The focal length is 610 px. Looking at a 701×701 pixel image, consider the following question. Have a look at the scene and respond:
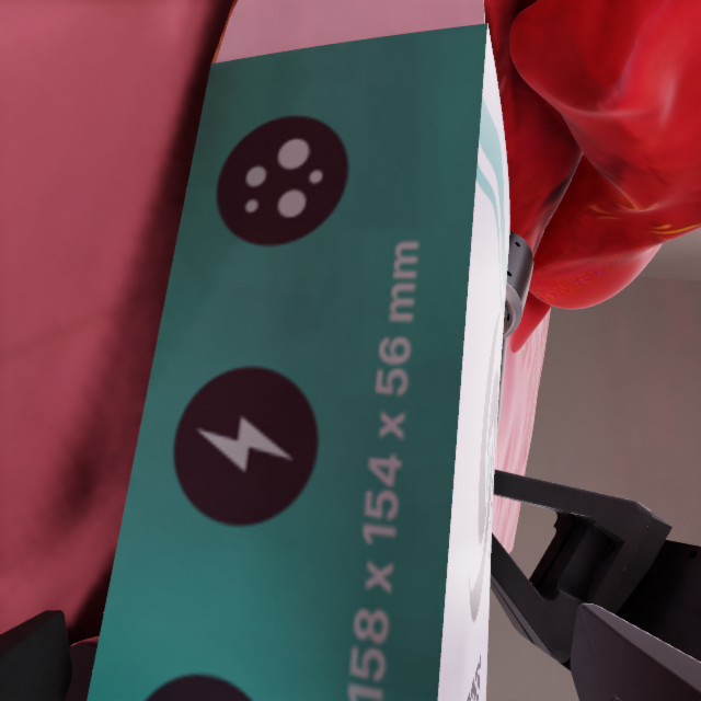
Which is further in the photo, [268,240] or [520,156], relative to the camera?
[520,156]

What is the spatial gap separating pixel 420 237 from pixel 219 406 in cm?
4.5

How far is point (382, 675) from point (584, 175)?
58.5 centimetres

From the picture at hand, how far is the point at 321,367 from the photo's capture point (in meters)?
0.102

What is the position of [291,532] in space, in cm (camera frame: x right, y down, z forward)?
(-0.9, 2.9, 9.6)

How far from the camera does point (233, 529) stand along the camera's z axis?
0.325ft

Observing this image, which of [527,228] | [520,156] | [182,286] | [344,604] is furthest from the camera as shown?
[527,228]

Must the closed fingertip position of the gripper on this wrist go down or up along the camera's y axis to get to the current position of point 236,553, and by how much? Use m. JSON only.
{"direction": "up", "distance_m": 0.018}

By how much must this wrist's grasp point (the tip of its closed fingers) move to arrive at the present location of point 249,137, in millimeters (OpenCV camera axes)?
(-15, -91, 11)

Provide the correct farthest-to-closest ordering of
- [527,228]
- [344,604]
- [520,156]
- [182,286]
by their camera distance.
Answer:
1. [527,228]
2. [520,156]
3. [182,286]
4. [344,604]

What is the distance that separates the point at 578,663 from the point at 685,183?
0.435 metres

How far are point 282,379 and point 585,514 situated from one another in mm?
181

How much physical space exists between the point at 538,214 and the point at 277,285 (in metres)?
0.510

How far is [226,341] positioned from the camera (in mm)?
108

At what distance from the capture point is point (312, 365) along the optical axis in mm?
102

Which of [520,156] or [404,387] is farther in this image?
[520,156]

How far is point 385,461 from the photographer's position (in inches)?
3.73

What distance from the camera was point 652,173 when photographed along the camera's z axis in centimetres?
43.2

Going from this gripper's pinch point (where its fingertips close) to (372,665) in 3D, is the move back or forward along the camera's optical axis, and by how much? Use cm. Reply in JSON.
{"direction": "back", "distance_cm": 1.9}

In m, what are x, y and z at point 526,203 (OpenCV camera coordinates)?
(0.156, -0.131, 0.545)

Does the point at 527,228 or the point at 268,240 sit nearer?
the point at 268,240

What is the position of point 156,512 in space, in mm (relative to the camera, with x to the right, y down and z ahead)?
(-33, 27, 104)

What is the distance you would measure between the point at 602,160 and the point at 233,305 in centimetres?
42.3

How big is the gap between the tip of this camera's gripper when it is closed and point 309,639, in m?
0.017

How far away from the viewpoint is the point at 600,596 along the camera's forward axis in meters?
0.228

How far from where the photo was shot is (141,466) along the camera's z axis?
0.351 feet

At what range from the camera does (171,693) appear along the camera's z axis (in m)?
0.095
